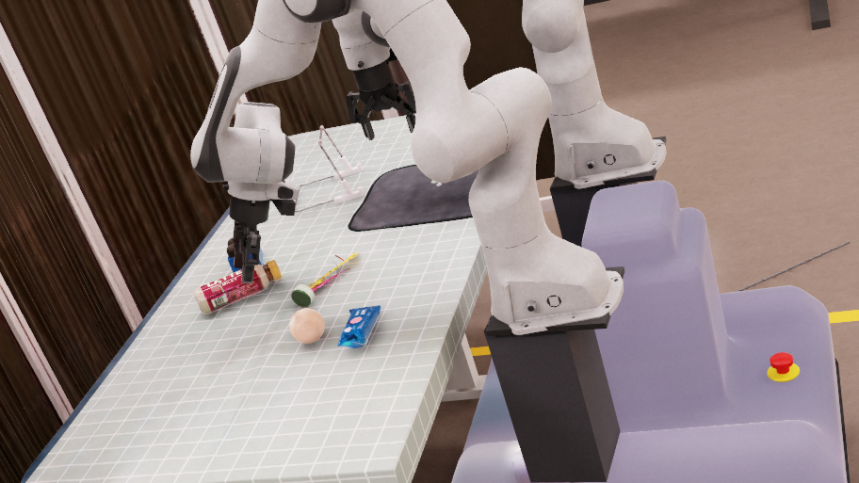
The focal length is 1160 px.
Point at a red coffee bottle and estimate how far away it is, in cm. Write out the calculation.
Position in the image: (224, 292)
Edges: (197, 303), (271, 271)
Apparent size = √((271 - 197)² + (303 - 271)²) = 81 px
Physical size ≈ 15.5 cm
Distance = focal length · physical size / apparent size = 1160 · 15.5 / 81 = 222.0 cm
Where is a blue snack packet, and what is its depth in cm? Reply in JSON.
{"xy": [362, 321], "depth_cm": 200.8}
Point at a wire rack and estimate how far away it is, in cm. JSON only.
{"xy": [347, 198], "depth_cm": 255.8}
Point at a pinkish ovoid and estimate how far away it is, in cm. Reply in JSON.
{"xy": [304, 328], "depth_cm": 203.0}
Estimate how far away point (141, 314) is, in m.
3.023
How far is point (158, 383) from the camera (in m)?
2.105
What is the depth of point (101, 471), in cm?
190.8
